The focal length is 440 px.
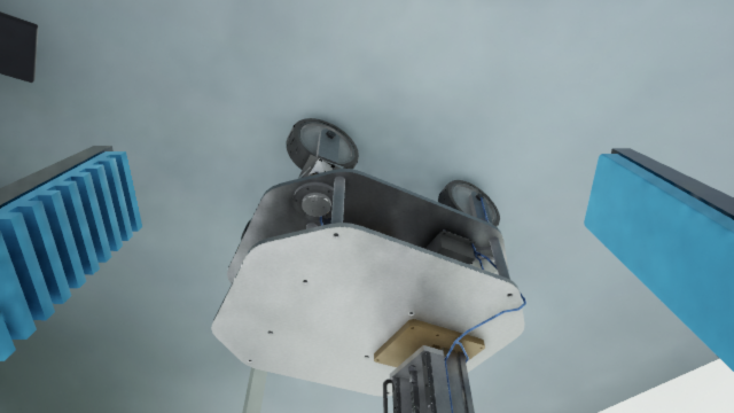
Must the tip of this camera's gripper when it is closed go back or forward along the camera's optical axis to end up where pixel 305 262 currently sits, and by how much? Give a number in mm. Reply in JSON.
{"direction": "forward", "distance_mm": 688}

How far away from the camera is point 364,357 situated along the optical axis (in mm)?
1008

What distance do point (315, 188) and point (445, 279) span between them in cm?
29.3

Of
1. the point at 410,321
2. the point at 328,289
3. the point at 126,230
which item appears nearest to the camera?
the point at 126,230

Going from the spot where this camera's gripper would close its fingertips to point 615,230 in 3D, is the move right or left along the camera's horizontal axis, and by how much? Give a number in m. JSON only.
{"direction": "right", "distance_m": 0.046}

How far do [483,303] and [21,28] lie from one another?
105.9 centimetres

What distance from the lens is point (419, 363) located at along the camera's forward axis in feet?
2.998

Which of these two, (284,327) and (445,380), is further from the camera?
(284,327)

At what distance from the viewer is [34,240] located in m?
0.063

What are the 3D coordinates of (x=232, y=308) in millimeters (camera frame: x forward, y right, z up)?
(873, -265, -200)

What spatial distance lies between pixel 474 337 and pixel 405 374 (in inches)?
6.55

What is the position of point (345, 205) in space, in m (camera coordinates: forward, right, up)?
(0.880, -0.042, 0.001)

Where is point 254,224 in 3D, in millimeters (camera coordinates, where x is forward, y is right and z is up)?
(915, -233, -37)

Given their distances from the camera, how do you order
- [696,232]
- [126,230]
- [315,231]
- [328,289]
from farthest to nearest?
[328,289] → [315,231] → [126,230] → [696,232]

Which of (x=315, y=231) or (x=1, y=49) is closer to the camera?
(x=315, y=231)

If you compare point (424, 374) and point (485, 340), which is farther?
point (485, 340)

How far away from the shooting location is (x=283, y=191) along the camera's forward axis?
2.797ft

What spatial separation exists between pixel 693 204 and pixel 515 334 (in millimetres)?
959

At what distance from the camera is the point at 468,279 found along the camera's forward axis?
81.1cm

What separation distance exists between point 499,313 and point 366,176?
0.371 metres

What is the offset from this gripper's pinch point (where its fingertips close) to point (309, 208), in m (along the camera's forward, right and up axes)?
(0.769, -0.111, -0.007)

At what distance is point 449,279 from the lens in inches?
31.94

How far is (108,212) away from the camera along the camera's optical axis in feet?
0.258

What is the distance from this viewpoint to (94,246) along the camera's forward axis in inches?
3.02

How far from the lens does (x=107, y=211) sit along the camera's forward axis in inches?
3.09

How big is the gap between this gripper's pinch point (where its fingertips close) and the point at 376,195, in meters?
0.773

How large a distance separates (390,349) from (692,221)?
94.3cm
